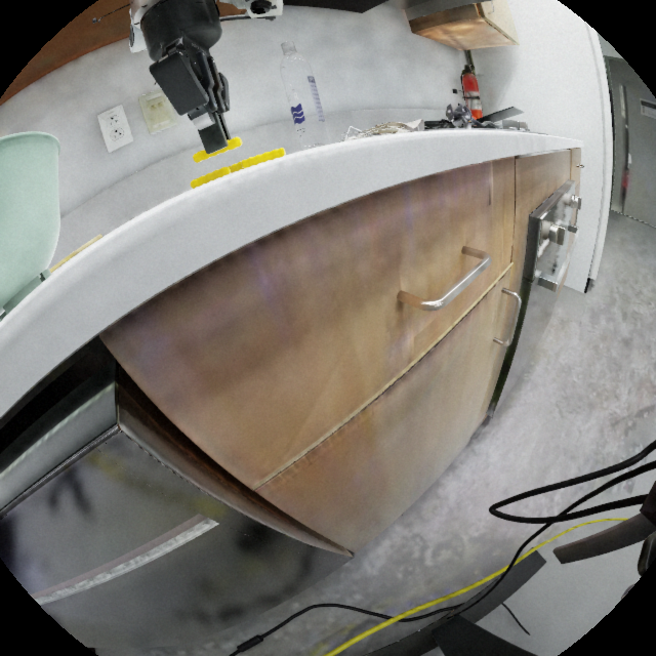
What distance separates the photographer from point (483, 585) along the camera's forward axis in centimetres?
42.4

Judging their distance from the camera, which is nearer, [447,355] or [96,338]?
[96,338]

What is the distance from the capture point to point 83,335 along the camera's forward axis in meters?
0.074

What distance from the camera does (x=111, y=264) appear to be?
0.240 feet

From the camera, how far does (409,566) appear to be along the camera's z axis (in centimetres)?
54.1

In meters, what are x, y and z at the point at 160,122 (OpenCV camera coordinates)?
(-0.396, -0.485, 0.438)

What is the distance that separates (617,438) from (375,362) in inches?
45.21

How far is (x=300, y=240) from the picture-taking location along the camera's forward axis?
0.135 metres

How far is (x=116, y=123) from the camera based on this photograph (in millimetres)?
373

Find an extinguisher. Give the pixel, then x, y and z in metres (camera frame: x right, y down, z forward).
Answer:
(470, 101), at (0.682, -1.078, 0.875)

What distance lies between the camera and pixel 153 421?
127 mm

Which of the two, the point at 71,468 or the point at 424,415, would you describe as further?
the point at 424,415

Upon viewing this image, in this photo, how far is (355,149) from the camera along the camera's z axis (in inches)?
4.40

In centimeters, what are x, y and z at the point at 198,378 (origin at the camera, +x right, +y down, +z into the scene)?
(-6.6, 2.6, 12.9)

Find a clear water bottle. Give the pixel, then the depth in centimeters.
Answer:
[314, 115], 48.3 centimeters

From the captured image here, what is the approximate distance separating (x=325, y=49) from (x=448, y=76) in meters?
0.757

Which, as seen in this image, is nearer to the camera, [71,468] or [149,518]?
[71,468]

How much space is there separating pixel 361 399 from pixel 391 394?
4.4cm

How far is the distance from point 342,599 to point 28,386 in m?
0.863

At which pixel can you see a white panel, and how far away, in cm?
(599, 241), 93.0 cm
